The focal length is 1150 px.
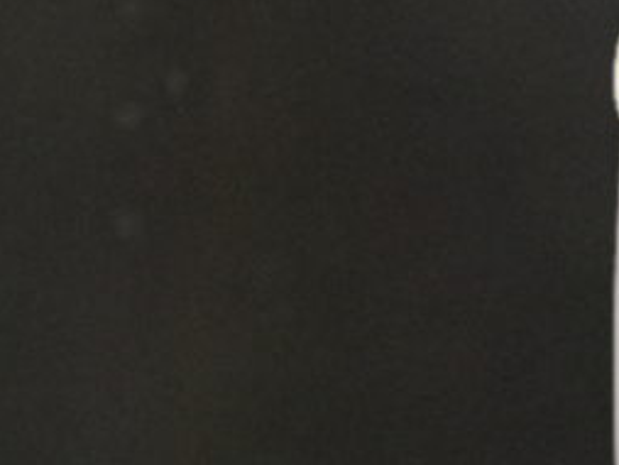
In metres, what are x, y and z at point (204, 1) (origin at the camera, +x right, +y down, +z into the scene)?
(-0.091, -0.199, 1.002)

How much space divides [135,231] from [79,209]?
5.1 centimetres

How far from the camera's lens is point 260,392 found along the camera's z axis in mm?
973

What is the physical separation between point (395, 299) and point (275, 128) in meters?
0.180

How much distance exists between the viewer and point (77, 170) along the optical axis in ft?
3.236

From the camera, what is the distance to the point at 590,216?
0.994 m

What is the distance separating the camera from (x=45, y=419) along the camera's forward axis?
96.7 centimetres

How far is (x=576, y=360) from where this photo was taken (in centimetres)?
98.3

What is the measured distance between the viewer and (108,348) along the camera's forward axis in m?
0.974

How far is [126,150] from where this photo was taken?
3.245ft

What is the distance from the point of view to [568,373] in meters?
0.982

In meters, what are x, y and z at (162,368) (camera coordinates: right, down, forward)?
(-0.125, 0.115, 0.973)

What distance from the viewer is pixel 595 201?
99.6cm

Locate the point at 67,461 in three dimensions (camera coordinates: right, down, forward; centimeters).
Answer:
(-20.4, 19.3, 96.4)
